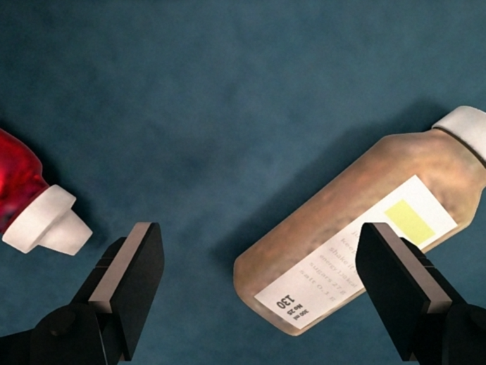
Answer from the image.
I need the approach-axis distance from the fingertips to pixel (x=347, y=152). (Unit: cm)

7.9 centimeters in the pointing direction.

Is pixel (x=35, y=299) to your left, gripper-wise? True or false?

True

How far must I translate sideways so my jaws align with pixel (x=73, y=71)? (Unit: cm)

9.9 centimeters left, approximately.

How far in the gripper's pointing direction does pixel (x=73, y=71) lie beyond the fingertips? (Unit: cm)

7.9 centimeters or so.

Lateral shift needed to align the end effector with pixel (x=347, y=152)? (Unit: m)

Probably 0.057 meters right.

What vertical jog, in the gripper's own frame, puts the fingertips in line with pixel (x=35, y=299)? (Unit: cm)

It's 11.4 centimeters down.

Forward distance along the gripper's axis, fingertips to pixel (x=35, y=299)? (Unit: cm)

7.8 centimeters forward.

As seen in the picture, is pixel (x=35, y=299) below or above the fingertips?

In the picture, pixel (x=35, y=299) is below the fingertips.

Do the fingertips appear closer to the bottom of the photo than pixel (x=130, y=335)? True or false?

False.

